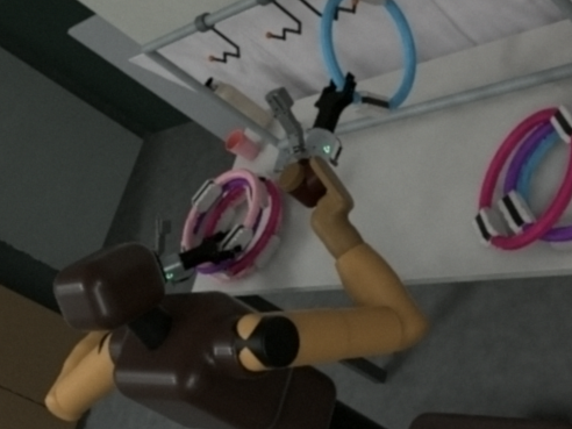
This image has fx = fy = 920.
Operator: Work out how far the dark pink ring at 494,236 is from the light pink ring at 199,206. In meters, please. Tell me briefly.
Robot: About 0.9 m, straight-line.
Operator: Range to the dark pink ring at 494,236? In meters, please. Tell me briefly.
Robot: Somewhere near 1.8 m.
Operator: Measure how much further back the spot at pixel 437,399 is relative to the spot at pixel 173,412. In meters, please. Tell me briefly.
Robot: 1.1 m farther.
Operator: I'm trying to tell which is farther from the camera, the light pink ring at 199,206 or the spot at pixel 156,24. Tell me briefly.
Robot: The spot at pixel 156,24, it's more distant.
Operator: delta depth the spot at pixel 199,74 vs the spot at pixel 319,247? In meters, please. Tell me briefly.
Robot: by 0.5 m
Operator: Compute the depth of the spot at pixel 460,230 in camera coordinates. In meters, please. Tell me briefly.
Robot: It's 1.9 m away.
